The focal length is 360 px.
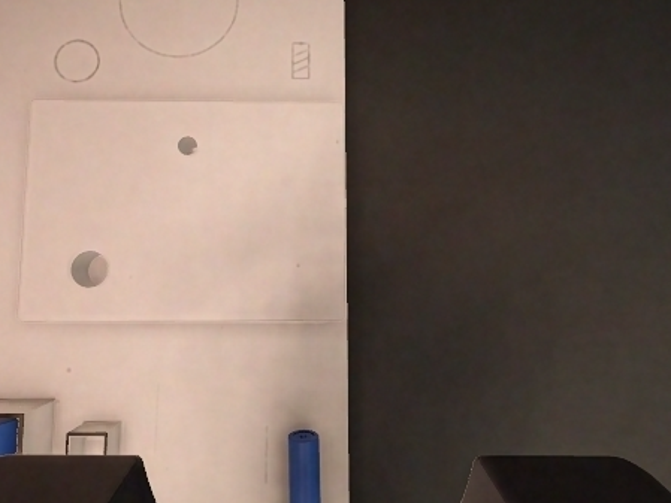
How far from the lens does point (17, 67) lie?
0.178 meters

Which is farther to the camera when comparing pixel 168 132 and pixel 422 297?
pixel 422 297

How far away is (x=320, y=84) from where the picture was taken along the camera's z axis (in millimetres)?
193

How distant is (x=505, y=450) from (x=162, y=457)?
171 millimetres

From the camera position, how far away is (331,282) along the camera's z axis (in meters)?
0.169

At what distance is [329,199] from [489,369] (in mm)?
120

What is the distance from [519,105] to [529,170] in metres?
0.037

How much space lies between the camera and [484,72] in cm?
21.0

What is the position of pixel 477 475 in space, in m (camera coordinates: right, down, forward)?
(0.017, 0.027, 0.045)

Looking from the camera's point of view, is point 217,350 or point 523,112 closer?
point 217,350

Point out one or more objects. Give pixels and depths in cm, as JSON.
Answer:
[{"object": "thin blue rod", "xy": [308, 457], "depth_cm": 15.9}]

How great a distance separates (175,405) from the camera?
16.9 cm

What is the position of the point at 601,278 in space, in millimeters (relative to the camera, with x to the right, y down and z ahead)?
(139, 15, 204)

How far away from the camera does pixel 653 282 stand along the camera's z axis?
207 millimetres

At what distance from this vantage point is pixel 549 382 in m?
0.195

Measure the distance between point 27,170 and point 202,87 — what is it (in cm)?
9.3

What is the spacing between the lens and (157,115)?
169mm

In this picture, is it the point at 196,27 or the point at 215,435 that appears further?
the point at 196,27
